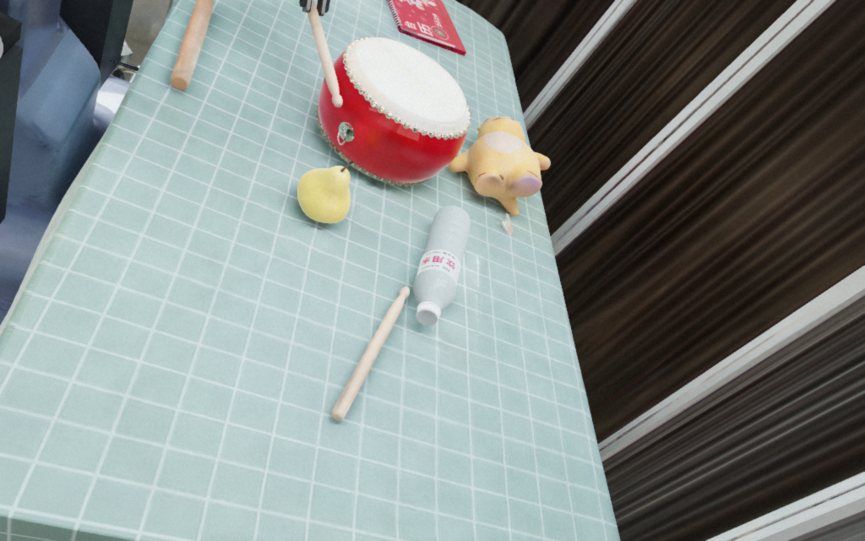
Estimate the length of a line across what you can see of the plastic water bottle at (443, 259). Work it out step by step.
Real span ≈ 5.7 cm
Edges: (423, 253), (461, 265)
Span in pixels = √((461 - 423)² + (265 - 253)²) = 40 px
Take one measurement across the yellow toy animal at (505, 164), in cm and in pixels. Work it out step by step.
Real span ≈ 14.1 cm
Edges: (476, 140), (538, 190)
Span in pixels = √((538 - 476)² + (190 - 140)²) = 80 px
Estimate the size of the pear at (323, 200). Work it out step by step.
Real span ≈ 7.2 cm
Edges: (322, 222), (325, 168)
Span in pixels = √((325 - 322)² + (222 - 168)²) = 54 px
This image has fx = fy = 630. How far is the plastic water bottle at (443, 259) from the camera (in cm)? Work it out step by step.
Depth = focal length · real span / span in pixels = 630 · 5.7 / 40 = 89.8 cm
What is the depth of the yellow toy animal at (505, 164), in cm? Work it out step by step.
Depth = focal length · real span / span in pixels = 630 · 14.1 / 80 = 111.0 cm
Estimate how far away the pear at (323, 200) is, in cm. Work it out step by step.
Depth = focal length · real span / span in pixels = 630 · 7.2 / 54 = 84.0 cm
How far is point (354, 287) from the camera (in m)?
0.840
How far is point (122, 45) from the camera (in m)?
1.320
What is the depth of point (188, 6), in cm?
103.1
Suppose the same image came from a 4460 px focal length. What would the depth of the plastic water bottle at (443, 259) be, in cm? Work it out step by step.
Depth = focal length · real span / span in pixels = 4460 · 5.7 / 40 = 635.5 cm
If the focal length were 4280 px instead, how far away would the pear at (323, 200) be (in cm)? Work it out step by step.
Depth = focal length · real span / span in pixels = 4280 · 7.2 / 54 = 570.7 cm
